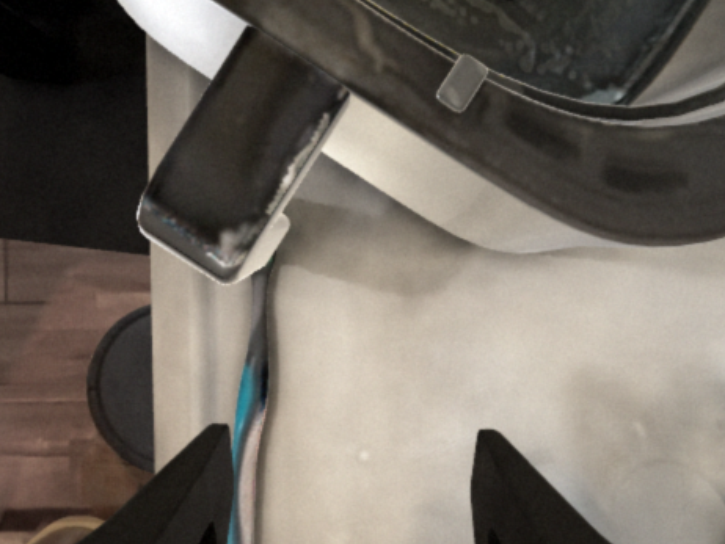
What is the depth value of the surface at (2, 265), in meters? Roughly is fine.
1.23
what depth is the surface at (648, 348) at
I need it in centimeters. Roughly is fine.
32
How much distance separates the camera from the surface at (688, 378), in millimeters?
320
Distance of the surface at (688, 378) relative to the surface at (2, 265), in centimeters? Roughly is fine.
122
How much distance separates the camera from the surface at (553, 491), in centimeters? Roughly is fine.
9
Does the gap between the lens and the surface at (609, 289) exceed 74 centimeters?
nope
